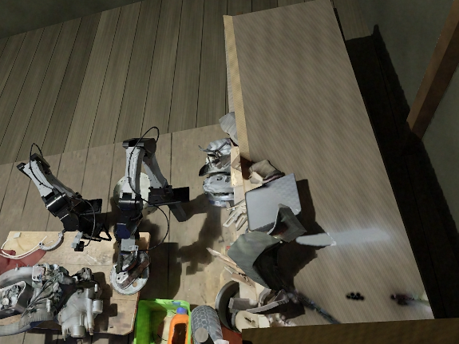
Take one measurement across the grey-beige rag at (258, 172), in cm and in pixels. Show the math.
Real span ≈ 10.5 cm
Edge pixels: (249, 181), (270, 162)
Apparent span = sqrt((270 - 249)^2 + (181 - 162)^2) = 28 px
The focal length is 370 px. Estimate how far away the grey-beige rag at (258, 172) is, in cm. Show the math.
Depth = focal length * real span / apparent span = 370 * 10.5 / 28 = 138.8 cm
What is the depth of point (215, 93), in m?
2.433
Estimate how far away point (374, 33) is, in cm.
226.1
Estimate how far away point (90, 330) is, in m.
1.483
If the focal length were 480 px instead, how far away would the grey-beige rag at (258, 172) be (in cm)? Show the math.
Depth = focal length * real span / apparent span = 480 * 10.5 / 28 = 180.0 cm
